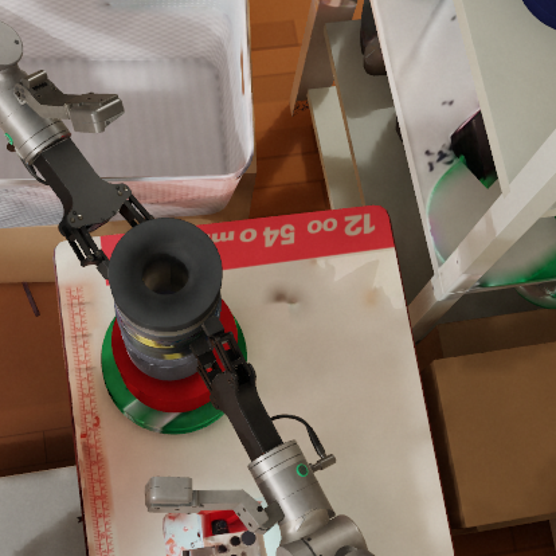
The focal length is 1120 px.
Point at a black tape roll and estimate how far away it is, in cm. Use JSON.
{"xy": [149, 270], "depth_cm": 117.5}
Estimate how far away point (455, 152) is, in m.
1.805
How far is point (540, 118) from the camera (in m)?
1.412
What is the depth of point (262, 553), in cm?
143.3
